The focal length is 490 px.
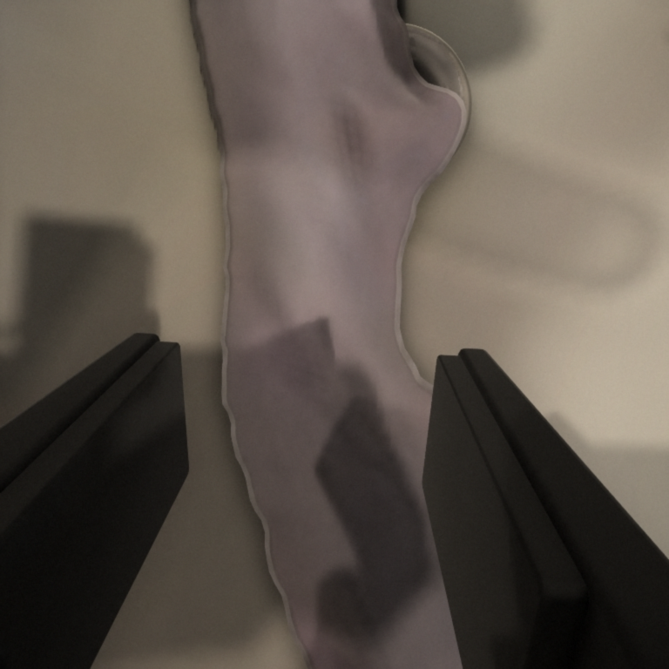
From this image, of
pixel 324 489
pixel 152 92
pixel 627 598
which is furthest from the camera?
pixel 152 92

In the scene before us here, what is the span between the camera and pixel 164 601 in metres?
0.130

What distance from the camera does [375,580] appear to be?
113 millimetres

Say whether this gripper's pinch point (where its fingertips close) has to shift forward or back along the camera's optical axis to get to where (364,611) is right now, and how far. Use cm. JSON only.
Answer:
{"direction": "forward", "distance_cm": 3.7}

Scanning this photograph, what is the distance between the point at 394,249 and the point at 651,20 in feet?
0.338

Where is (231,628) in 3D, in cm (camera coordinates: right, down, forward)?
(-2.8, 7.9, 13.1)

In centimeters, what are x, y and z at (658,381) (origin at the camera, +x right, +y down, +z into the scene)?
(9.2, 1.4, 14.0)

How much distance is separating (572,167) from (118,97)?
0.463ft

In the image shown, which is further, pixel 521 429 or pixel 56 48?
pixel 56 48

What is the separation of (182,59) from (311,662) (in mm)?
173

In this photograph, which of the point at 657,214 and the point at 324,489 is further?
the point at 657,214

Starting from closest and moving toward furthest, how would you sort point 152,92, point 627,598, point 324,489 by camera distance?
1. point 627,598
2. point 324,489
3. point 152,92

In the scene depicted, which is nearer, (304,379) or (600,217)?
(304,379)

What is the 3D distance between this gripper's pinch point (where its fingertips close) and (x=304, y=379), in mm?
58

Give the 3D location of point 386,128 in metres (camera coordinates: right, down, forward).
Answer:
(0.014, -0.056, 0.134)

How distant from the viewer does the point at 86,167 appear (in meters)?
0.140

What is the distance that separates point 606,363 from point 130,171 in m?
0.153

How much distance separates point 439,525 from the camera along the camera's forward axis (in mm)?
63

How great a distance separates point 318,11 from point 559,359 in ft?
0.395

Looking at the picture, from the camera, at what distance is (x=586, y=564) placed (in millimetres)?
33

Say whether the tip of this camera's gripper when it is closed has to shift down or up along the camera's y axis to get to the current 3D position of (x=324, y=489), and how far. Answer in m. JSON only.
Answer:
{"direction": "down", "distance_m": 0.026}

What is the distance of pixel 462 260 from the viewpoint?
165 mm

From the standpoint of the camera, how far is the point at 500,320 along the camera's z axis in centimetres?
16.0

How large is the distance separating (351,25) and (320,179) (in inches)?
1.65

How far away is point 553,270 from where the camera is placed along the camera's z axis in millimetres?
158

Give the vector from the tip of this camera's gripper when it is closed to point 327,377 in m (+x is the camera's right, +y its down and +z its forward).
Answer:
(0.002, -0.001, 0.056)

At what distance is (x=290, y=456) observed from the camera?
12.6cm
